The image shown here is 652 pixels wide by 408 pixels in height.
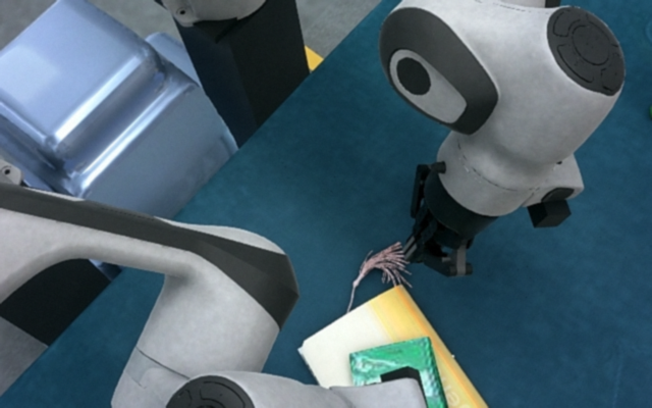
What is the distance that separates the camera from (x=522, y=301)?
35.67 inches

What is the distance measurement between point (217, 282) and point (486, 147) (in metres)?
0.234

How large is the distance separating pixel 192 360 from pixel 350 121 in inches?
22.00

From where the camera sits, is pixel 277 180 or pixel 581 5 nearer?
pixel 277 180

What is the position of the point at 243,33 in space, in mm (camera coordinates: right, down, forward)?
(-123, -255, 1141)

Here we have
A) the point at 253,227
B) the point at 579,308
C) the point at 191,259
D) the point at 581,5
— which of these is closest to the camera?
the point at 191,259

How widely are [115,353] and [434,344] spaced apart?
1.261 ft

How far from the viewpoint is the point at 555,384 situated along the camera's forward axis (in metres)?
0.861

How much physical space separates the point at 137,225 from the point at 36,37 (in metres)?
0.725

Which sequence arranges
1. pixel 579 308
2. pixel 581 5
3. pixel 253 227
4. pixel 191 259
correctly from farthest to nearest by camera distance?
pixel 581 5 > pixel 253 227 > pixel 579 308 > pixel 191 259

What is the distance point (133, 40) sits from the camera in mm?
1101

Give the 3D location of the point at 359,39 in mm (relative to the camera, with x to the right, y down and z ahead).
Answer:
(48, -236, 1096)

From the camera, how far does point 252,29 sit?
1151mm

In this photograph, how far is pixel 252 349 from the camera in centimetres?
55.9

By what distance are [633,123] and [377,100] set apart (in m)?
0.336

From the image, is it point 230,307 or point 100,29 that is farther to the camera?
point 100,29

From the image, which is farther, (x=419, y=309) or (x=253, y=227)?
(x=253, y=227)

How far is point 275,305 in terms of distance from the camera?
1.847 feet

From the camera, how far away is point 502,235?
945mm

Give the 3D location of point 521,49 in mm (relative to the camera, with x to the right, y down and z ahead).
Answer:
(137, -108, 535)

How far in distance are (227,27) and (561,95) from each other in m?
0.690

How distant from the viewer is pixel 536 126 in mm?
553

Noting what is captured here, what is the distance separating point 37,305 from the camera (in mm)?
1134
